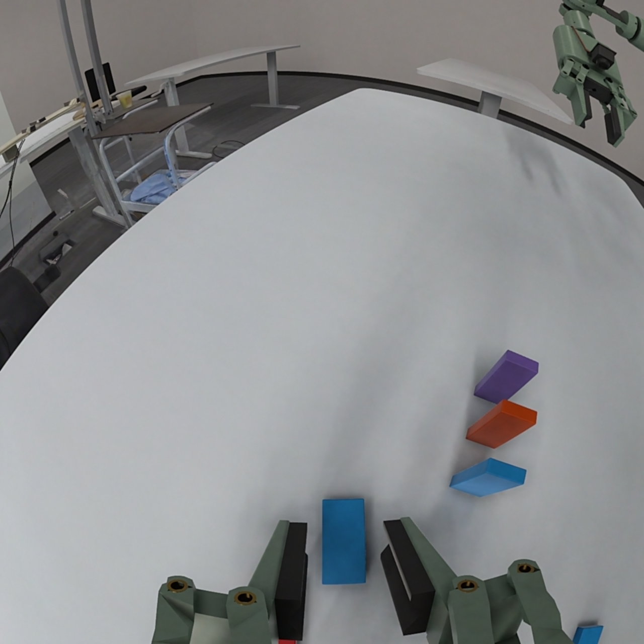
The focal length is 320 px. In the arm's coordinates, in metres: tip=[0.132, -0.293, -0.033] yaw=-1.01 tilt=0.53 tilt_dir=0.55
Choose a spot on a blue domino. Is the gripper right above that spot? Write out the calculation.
Blue domino: at (335, 514)
Spot straight below the gripper: (342, 540)
Gap right in the image ≈ -0.004 m
Gap up in the image ≈ 0.013 m
Image right, in the arm's axes = (cos(yaw), sin(yaw)) = (cos(-1.01), sin(-1.01)) = (0.532, -0.847)
Image up, in the arm's axes = (-sin(yaw), cos(yaw)) = (0.847, 0.532)
Move = gap right * image right + gap up * image up = -0.004 * (0.532, -0.847) + 0.013 * (0.847, 0.532) = (0.009, 0.010) m
New position = tip + move = (0.132, -0.293) + (0.009, 0.010) = (0.141, -0.283) m
Distance to move = sqrt(0.009^2 + 0.010^2) = 0.013 m
Lined up (within 0.02 m)? 0.013 < 0.02, so yes
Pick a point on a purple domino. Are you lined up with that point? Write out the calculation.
Purple domino: at (508, 383)
Spot straight below the gripper: (342, 540)
Gap right in the image ≈ 0.092 m
Gap up in the image ≈ 0.072 m
Image right, in the arm's axes = (cos(yaw), sin(yaw)) = (cos(-1.01), sin(-1.01)) = (0.532, -0.847)
Image up, in the arm's axes = (-sin(yaw), cos(yaw)) = (0.847, 0.532)
Move = gap right * image right + gap up * image up = 0.092 * (0.532, -0.847) + 0.072 * (0.847, 0.532) = (0.110, -0.040) m
New position = tip + move = (0.132, -0.293) + (0.110, -0.040) = (0.242, -0.333) m
Distance to move = sqrt(0.110^2 + (-0.040)^2) = 0.117 m
Lined up (within 0.02 m)? 0.117 >= 0.02, so no
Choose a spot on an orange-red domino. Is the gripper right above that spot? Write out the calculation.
Orange-red domino: at (490, 427)
Spot straight below the gripper: (342, 540)
Gap right in the image ≈ 0.075 m
Gap up in the image ≈ 0.048 m
Image right, in the arm's axes = (cos(yaw), sin(yaw)) = (cos(-1.01), sin(-1.01)) = (0.532, -0.847)
Image up, in the arm's axes = (-sin(yaw), cos(yaw)) = (0.847, 0.532)
Move = gap right * image right + gap up * image up = 0.075 * (0.532, -0.847) + 0.048 * (0.847, 0.532) = (0.081, -0.038) m
New position = tip + move = (0.132, -0.293) + (0.081, -0.038) = (0.213, -0.331) m
Distance to move = sqrt(0.081^2 + (-0.038)^2) = 0.089 m
Lined up (within 0.02 m)? 0.089 >= 0.02, so no
